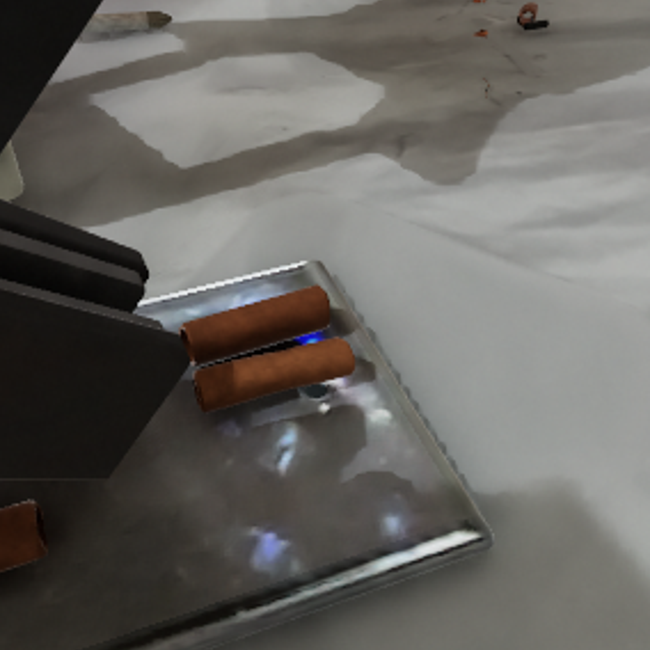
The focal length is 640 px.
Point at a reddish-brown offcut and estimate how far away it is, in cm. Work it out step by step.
Position in the image: (319, 360)
Endpoints: (194, 393), (351, 352)
Span in the image = sqrt((351 - 194)^2 + (393 - 352)^2) = 162 px
Physical span ≈ 2.8 cm
Depth = focal length * physical span / span in the image = 640 * 2.8 / 162 = 11.1 cm
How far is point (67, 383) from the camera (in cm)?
6.4
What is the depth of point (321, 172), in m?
0.172
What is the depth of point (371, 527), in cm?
9.6
